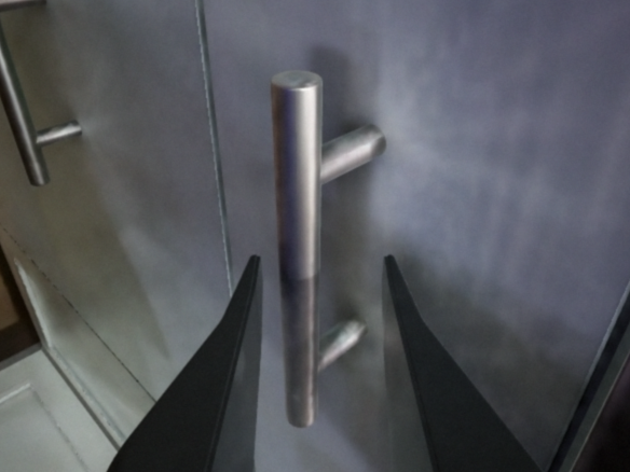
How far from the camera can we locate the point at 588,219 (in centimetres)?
11.9

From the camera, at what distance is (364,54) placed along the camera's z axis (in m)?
0.146

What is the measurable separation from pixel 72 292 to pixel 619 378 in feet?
1.729

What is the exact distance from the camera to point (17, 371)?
87.2 cm

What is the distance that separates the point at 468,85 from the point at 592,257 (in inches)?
1.90

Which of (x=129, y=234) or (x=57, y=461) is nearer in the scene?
(x=129, y=234)

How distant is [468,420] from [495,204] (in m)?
0.053

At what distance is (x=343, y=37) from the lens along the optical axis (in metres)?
0.149

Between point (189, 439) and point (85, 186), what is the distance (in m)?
0.300

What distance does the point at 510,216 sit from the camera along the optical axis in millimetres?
134

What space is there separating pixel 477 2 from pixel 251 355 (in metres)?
0.103

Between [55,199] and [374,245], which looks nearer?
[374,245]

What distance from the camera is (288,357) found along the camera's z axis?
0.175 metres

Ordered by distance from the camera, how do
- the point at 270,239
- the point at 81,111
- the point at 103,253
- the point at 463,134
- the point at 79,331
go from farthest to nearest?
the point at 79,331
the point at 103,253
the point at 81,111
the point at 270,239
the point at 463,134

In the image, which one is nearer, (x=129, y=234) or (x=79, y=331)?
(x=129, y=234)

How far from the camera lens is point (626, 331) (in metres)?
0.147

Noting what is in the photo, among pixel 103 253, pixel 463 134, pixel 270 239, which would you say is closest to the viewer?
pixel 463 134

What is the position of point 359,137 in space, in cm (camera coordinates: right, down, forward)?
(1.2, -2.7, 14.9)

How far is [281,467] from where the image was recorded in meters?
0.325

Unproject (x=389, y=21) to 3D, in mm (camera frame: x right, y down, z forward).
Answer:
(19, -54, 135)

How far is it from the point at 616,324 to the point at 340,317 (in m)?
0.103

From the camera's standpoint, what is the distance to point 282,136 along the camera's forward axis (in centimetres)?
12.8

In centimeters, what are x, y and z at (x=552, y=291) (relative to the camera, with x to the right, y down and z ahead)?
(5.9, 1.4, 13.4)
